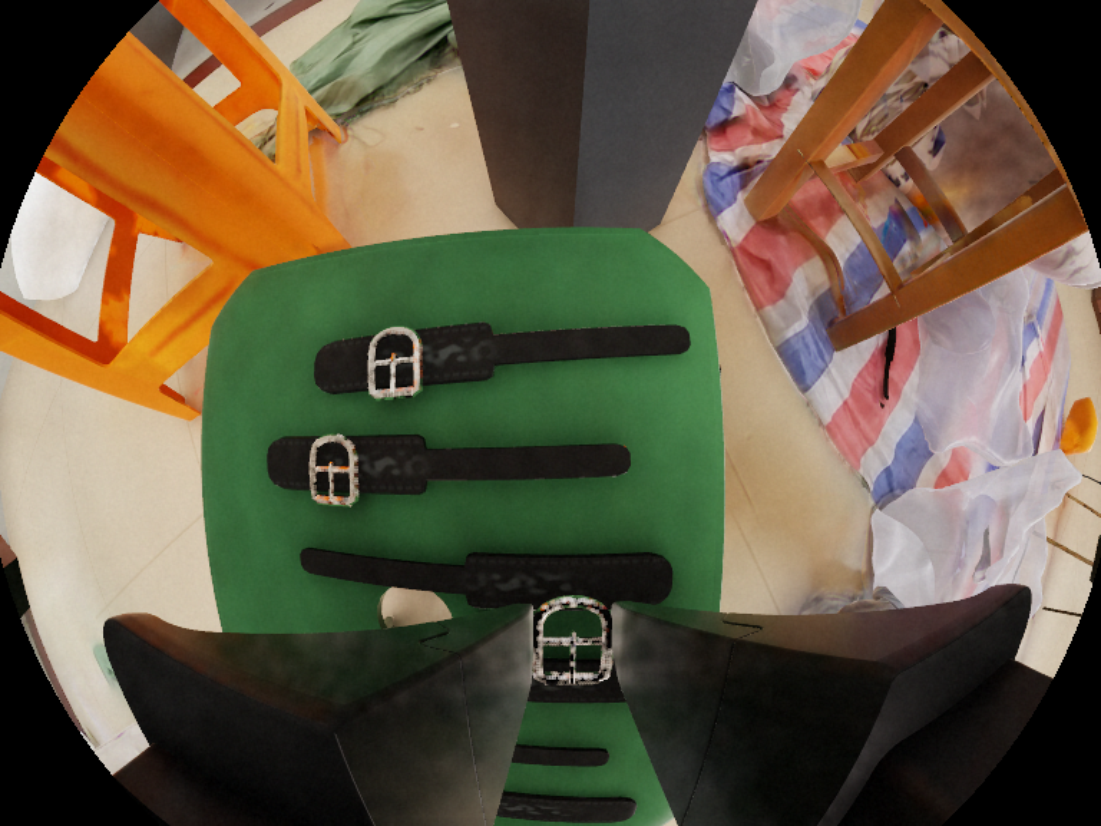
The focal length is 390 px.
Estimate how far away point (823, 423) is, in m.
0.386
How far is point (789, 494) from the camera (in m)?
0.387
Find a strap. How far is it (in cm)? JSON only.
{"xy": [458, 359], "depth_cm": 11.8}
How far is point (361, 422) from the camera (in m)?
0.120
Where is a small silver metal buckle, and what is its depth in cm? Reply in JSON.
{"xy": [565, 677], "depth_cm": 7.7}
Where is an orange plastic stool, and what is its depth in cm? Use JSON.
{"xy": [169, 185], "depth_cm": 14.3}
